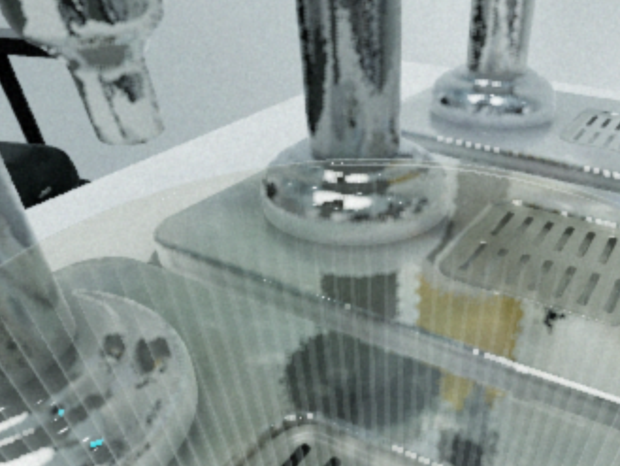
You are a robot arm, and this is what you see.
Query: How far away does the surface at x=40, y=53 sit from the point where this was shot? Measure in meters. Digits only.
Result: 1.037
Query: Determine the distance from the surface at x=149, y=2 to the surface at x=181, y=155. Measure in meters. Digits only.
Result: 0.427
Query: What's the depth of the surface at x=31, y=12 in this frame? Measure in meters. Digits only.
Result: 0.084
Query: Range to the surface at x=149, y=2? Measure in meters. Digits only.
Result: 0.089
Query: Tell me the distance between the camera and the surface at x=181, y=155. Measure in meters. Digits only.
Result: 0.508
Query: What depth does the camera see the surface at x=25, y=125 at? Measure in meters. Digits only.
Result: 1.153
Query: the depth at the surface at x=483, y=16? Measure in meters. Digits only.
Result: 0.467
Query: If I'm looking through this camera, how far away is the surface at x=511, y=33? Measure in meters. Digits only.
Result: 0.462
